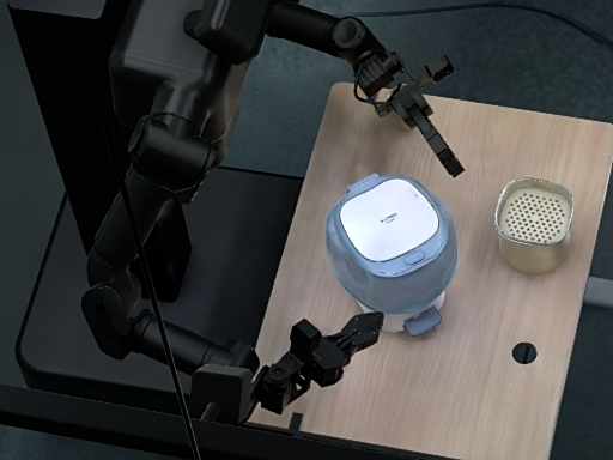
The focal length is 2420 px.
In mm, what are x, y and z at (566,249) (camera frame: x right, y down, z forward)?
(505, 38, 4706)

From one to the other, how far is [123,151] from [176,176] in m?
0.388

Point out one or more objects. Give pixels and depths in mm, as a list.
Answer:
- perforated beige container [536, 192]: 4698 mm
- beige strainer bucket [541, 265]: 4683 mm

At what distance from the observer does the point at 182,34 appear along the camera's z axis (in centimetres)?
436.5

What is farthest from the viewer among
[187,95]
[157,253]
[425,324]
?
[157,253]

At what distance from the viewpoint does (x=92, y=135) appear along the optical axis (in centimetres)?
464.6

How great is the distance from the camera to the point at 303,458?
2.927 meters

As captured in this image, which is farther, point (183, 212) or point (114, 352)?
point (183, 212)

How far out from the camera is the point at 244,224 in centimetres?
525.2

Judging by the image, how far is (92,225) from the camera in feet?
16.246

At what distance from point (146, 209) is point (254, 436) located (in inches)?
55.88

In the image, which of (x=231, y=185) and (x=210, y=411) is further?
(x=231, y=185)

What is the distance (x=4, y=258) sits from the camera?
563.1 cm

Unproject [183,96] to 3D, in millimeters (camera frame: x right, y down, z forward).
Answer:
(-219, -238, 4318)

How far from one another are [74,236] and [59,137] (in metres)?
0.626

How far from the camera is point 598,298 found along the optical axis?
17.733 feet

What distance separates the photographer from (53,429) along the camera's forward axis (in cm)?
300.1

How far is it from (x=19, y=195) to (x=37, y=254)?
172 millimetres
